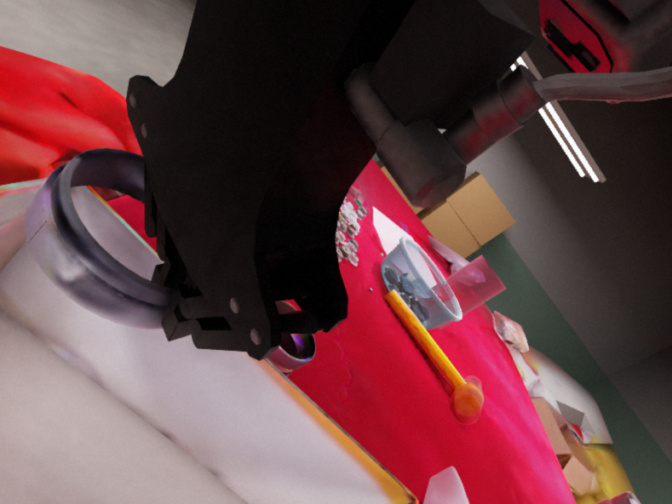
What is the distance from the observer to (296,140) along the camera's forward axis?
75 millimetres

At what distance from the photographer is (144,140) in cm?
12.5

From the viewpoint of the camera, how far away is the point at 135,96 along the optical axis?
12.3 cm

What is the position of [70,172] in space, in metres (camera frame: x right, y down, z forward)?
(-0.089, -0.026, 0.144)

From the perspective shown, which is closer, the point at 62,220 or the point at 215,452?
the point at 62,220

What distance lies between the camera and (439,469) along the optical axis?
1.849 feet

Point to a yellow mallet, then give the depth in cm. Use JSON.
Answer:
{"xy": [459, 408], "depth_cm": 72.8}

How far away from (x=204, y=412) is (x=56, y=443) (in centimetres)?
7.8

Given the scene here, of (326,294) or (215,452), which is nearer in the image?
(326,294)

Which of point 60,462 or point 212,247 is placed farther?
point 60,462

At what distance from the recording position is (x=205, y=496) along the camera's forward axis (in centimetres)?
27.0

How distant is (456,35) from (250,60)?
0.042 meters

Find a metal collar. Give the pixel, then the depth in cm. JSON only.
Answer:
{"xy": [106, 285], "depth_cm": 13.8}

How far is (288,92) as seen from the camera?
0.074m

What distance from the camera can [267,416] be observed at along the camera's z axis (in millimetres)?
262

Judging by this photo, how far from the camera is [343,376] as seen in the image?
51.5 centimetres

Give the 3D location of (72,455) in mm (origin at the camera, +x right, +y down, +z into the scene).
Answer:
(-145, 113, 229)

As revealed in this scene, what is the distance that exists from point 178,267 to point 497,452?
87.4 cm

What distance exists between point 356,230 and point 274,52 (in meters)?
0.868
